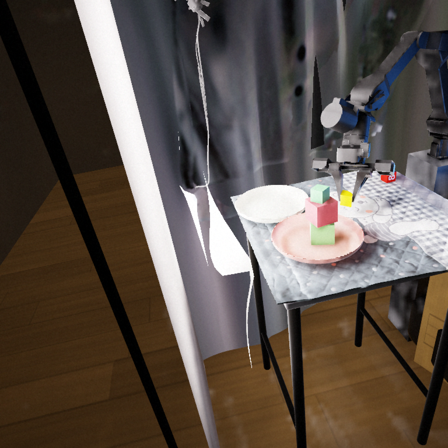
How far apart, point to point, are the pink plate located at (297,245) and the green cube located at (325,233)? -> It's about 6.8cm.
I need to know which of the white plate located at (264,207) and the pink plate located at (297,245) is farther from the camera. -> The white plate is the more distant one.
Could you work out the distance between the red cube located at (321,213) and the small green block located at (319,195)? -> Approximately 3.9cm.
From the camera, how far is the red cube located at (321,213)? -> 71.9cm.
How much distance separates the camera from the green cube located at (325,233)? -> Roughly 74.6cm from the viewpoint.
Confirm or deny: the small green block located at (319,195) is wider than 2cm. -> yes
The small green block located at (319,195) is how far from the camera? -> 71.1cm.
